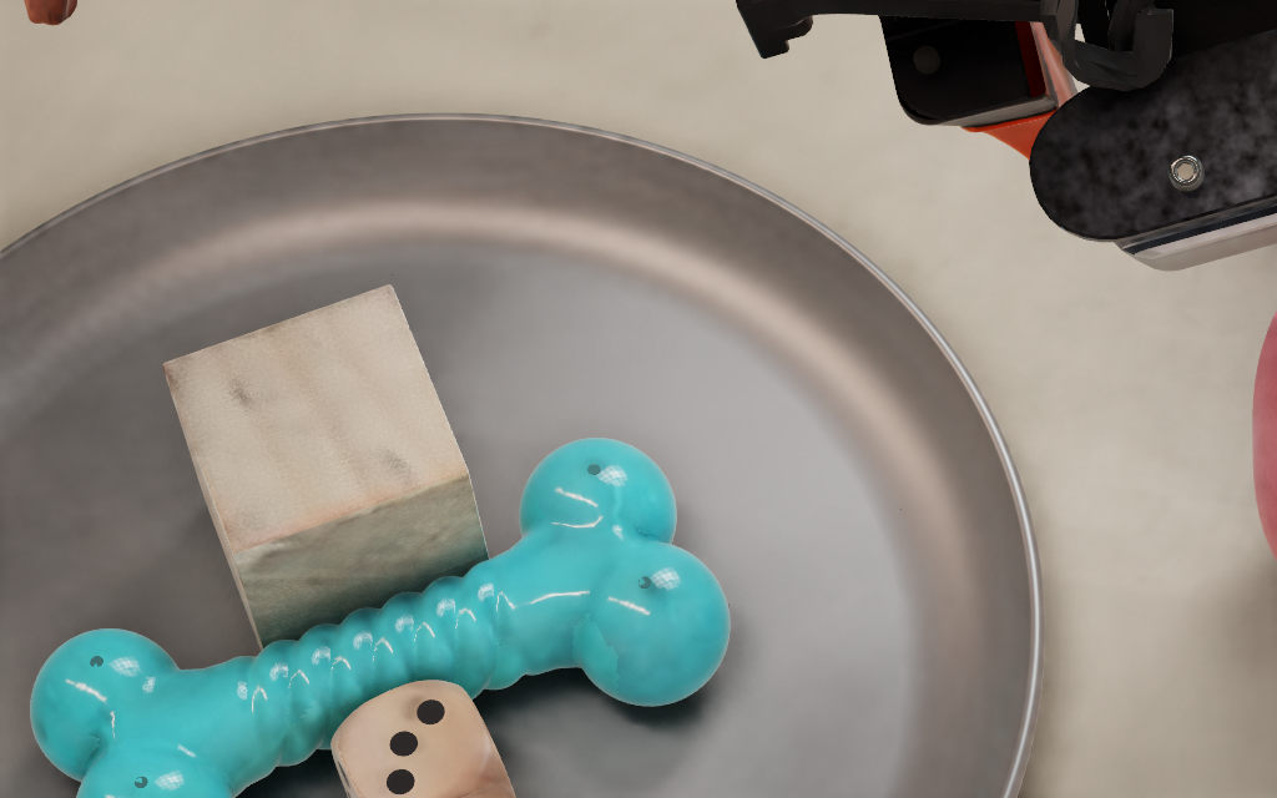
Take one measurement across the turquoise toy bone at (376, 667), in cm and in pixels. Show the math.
Physical size ≈ 12.3 cm
Edge pixels: (81, 784), (682, 548)
Size in pixels = √((682 - 81)² + (784 - 548)²) = 646 px
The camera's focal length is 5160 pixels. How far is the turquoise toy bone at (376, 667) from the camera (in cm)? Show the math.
Distance = focal length · physical size / size in pixels = 5160 · 12.3 / 646 = 98.2 cm
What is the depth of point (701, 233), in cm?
106.3
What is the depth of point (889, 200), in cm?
107.3
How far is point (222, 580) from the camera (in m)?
1.03
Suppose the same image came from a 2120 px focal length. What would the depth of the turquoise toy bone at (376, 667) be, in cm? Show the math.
Distance = focal length · physical size / size in pixels = 2120 · 12.3 / 646 = 40.4 cm
